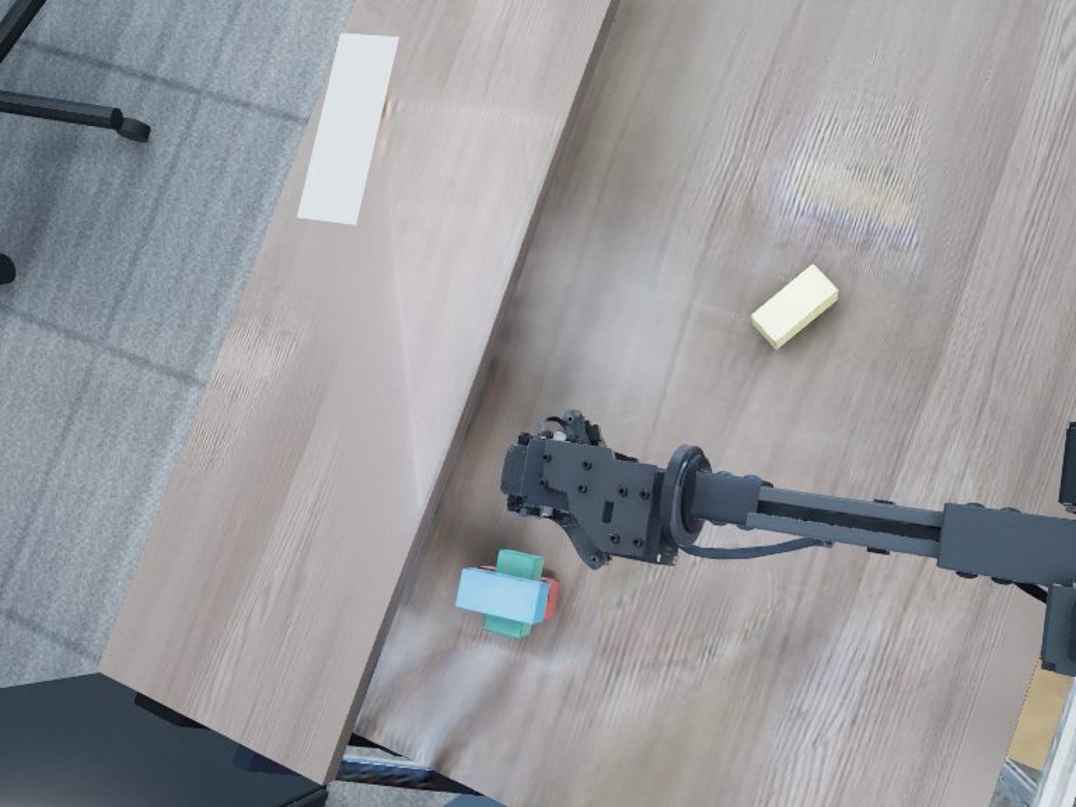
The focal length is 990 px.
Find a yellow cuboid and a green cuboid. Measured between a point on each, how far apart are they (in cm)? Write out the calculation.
Yellow cuboid: at (783, 306), depth: about 75.0 cm
Green cuboid: at (510, 563), depth: about 74.1 cm
Difference in the image plane: about 28.3 cm
Depth difference = 75.0 - 74.1 = 0.9 cm
Total distance = sqrt(difference in the image plane^2 + depth difference^2) = sqrt(28.3^2 + 0.9^2) = 28.3 cm
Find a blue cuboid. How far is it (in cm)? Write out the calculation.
Pixel: (530, 598)
Edge pixels: (459, 586), (546, 605)
Apparent span = sqrt((546 - 459)^2 + (605 - 586)^2) = 89 px
Physical span: about 6.4 cm
Distance from the camera = focal length * physical span / apparent span = 990 * 6.4 / 89 = 71.2 cm
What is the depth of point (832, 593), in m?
0.737
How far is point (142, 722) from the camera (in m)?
1.525
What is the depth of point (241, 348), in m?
0.748
